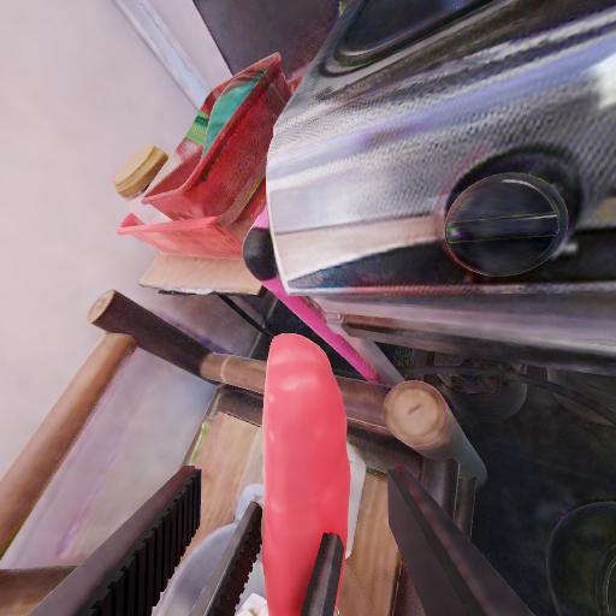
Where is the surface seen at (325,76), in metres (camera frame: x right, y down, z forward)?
(0.012, -0.160, 0.202)

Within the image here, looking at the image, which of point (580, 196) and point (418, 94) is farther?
point (418, 94)

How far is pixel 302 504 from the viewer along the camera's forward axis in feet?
0.460

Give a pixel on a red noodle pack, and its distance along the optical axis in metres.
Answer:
(312, 455), 0.147 metres

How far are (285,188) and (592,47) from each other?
14.5 cm

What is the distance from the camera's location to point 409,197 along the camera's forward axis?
14.7cm

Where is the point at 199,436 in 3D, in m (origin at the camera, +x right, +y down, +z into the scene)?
(-0.230, 0.270, 0.615)

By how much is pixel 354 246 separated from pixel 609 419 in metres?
0.439

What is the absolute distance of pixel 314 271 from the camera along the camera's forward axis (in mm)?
197

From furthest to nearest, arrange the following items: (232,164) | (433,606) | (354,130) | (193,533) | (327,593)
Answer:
(232,164) → (354,130) → (327,593) → (193,533) → (433,606)

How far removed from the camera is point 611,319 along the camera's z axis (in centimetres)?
15.3

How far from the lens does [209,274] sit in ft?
1.310

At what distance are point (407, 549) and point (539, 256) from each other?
4.52 inches

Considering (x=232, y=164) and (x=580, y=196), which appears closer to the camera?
(x=580, y=196)

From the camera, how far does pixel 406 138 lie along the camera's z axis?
0.143 metres

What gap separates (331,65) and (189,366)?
0.524 meters

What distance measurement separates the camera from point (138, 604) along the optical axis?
69mm

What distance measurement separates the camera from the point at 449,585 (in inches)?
2.43

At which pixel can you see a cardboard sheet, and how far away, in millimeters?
[201,278], 406 millimeters
